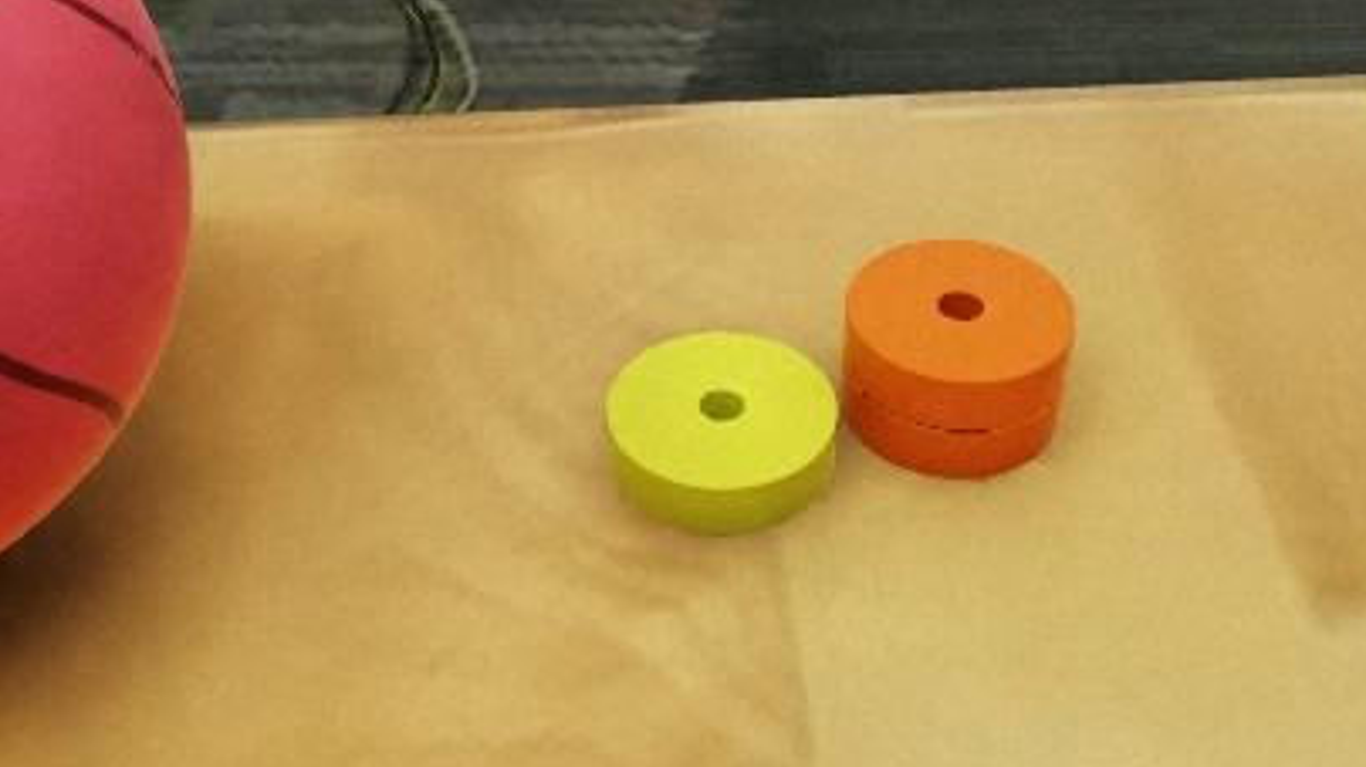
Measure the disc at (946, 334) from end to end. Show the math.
Real size ≈ 3.6 cm
Edge pixels: (841, 334), (1075, 334)
Apparent size = 1075 − 841 = 234 px
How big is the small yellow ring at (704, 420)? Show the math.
Real size ≈ 3.4 cm
Edge pixels: (609, 432), (834, 432)
Apparent size = 834 − 609 = 225 px
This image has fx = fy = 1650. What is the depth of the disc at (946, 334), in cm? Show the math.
Depth = focal length × real size / apparent size = 1650 × 3.6 / 234 = 25.4 cm
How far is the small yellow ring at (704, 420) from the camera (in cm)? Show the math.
Depth = focal length × real size / apparent size = 1650 × 3.4 / 225 = 24.9 cm
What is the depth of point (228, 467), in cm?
26.2
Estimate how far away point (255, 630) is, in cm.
23.6
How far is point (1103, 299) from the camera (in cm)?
29.6
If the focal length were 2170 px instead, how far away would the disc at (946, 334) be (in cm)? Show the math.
Depth = focal length × real size / apparent size = 2170 × 3.6 / 234 = 33.4 cm
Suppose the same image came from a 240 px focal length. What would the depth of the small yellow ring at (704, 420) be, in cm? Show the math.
Depth = focal length × real size / apparent size = 240 × 3.4 / 225 = 3.6 cm
